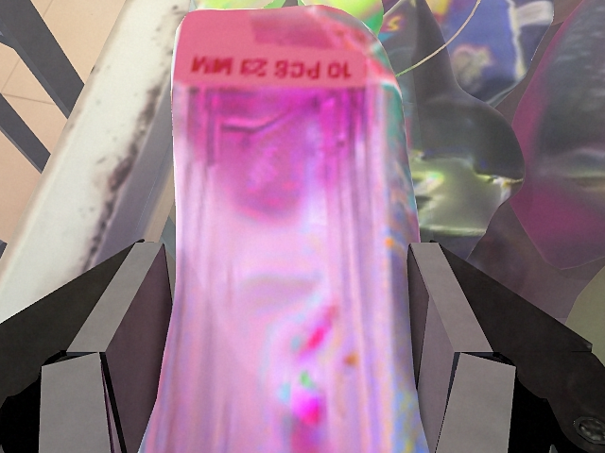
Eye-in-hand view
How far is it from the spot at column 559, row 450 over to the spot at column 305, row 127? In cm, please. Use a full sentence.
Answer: Measured point to point, the spot at column 559, row 450 and the spot at column 305, row 127 are 8.8 centimeters apart.
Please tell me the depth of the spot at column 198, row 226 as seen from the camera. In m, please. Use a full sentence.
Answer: In this image, the depth of the spot at column 198, row 226 is roughly 0.119 meters.
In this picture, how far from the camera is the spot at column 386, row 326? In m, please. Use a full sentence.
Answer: In this image, the depth of the spot at column 386, row 326 is roughly 0.108 meters.
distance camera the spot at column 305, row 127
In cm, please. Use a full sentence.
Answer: Looking through the camera, the spot at column 305, row 127 is about 12.8 centimeters away.
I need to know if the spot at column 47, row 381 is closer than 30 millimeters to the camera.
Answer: No.
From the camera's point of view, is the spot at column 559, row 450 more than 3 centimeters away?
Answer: Yes.
